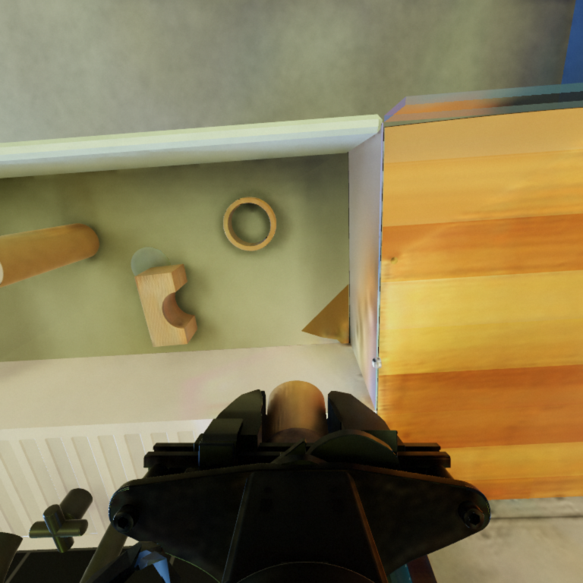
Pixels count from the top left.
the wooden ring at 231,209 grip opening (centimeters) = 4.0
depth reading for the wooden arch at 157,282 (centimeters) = 23.7
